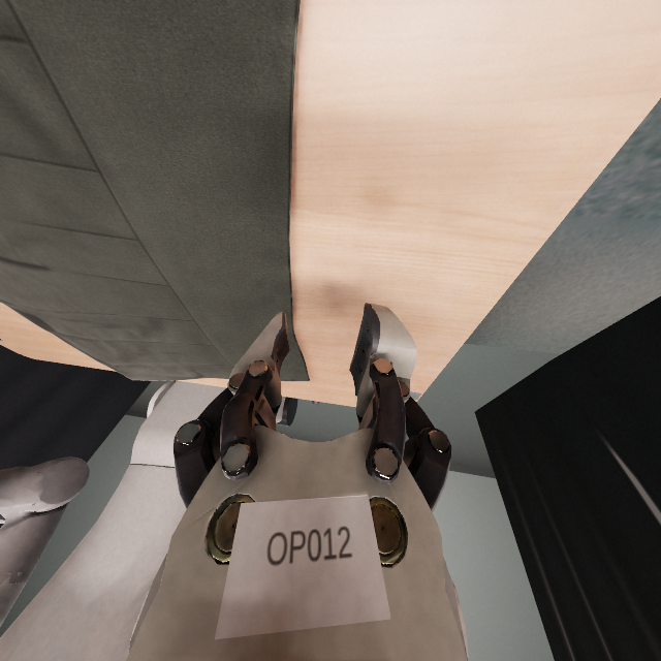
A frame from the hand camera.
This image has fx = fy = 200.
Find the depth of point <145, 369>. Reply in plain English.
Point <145, 369> sits about 36.6 cm away.
Tell me the distance from the viewpoint to point <652, 60>. Reply in plain English.
Around 7.6 cm.
Length of the straight line joining point <429, 360> and point <143, 84>? Reply in plain English.
Estimated: 28.9 cm.
I wonder if point <429, 360> is further away from the camera than point <143, 84>.
yep
camera to point <479, 216> distance pls
Reply in plain English.
The camera is 12.1 cm from point <479, 216>.
How far away does point <46, 117> sit from the point where this was shot? Reply in plain English.
Looks like 11.2 cm.
